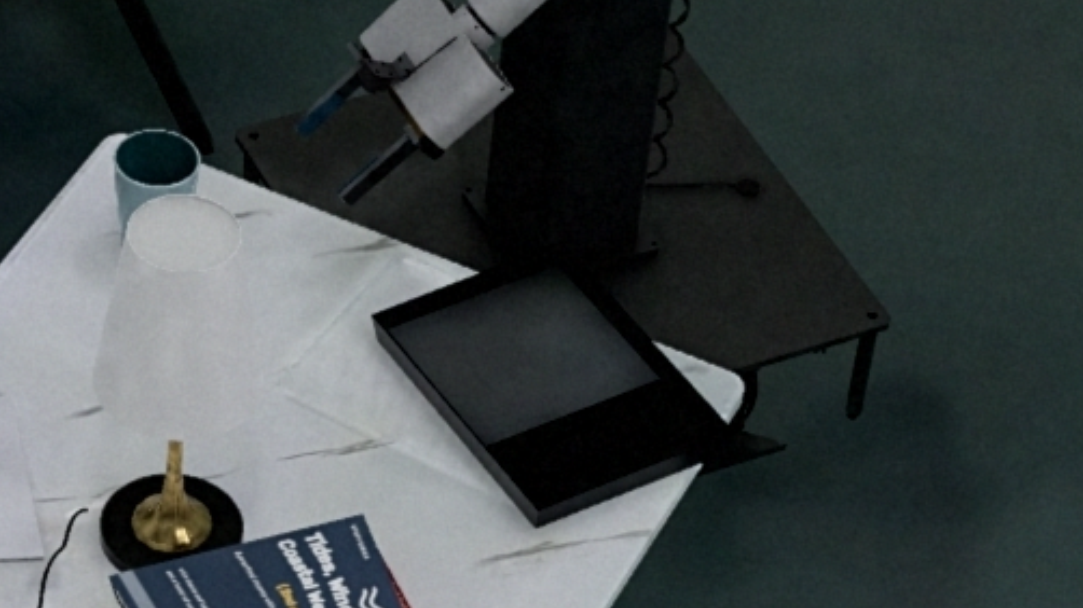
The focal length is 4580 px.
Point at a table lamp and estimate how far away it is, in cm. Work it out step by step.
Pixel: (186, 343)
Edge pixels: (93, 385), (262, 378)
Size in pixels = √((262 − 93)² + (385 − 378)²) = 169 px
Physical size ≈ 15.2 cm
Distance from the camera = focal length × physical size / size in pixels = 4580 × 15.2 / 169 = 411.9 cm
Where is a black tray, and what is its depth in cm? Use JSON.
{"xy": [531, 399], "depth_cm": 443.2}
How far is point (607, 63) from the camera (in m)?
5.010
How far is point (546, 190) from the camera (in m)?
5.122
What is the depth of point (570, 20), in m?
4.936
